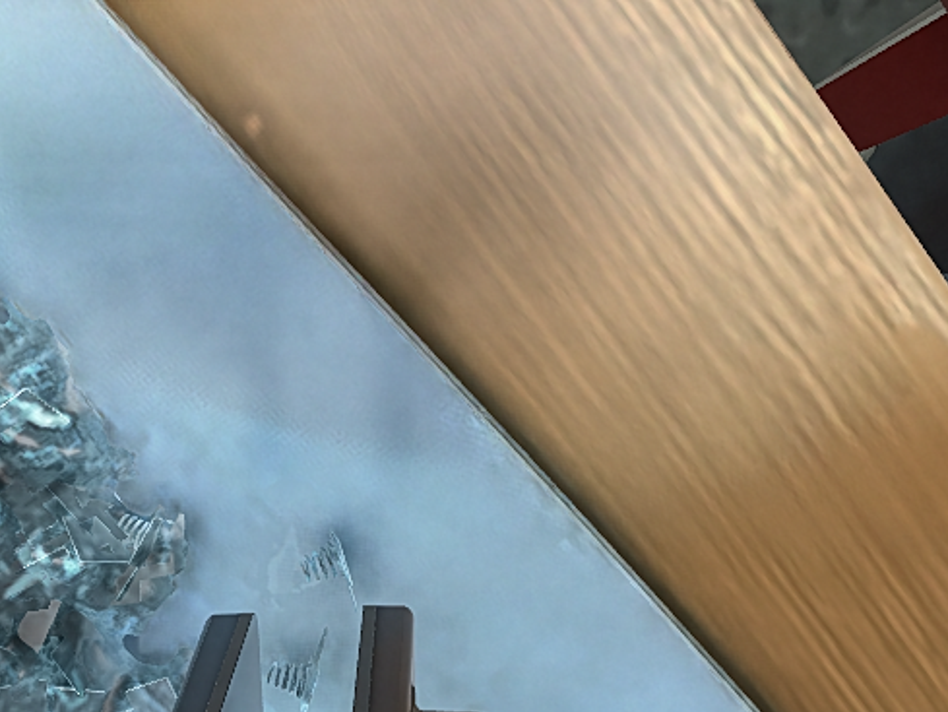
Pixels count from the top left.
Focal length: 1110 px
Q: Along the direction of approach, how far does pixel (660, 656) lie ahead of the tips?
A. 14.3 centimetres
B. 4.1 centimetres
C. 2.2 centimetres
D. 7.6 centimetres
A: B
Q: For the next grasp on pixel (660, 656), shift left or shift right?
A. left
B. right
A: B
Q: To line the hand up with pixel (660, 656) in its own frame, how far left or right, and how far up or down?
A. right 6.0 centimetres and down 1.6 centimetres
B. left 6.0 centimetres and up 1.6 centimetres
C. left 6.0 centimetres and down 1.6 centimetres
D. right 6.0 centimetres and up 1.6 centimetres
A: A
